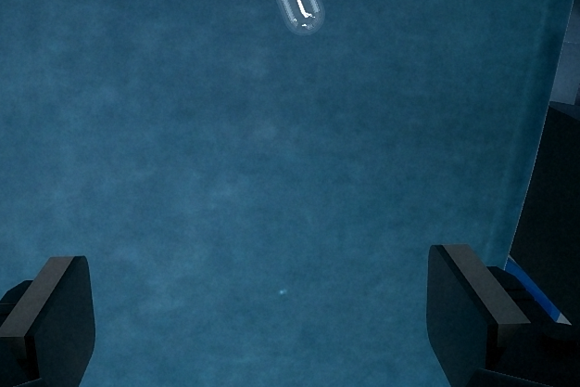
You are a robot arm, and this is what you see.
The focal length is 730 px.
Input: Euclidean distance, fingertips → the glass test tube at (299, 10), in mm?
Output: 208 mm.
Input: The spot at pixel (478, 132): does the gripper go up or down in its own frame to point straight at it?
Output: Down.
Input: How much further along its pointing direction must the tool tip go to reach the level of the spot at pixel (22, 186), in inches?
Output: 8.7 in.
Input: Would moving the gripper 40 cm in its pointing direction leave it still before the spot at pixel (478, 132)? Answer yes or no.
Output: No.
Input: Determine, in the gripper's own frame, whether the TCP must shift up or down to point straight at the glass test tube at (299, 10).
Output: Up.
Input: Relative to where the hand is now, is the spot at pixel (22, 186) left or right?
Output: Left.
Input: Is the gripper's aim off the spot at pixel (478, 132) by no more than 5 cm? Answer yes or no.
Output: No.
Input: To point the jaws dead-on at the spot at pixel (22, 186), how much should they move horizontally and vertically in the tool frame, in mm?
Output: 121 mm to the left and 45 mm down.
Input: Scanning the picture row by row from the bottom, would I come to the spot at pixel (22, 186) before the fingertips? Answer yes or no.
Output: No.
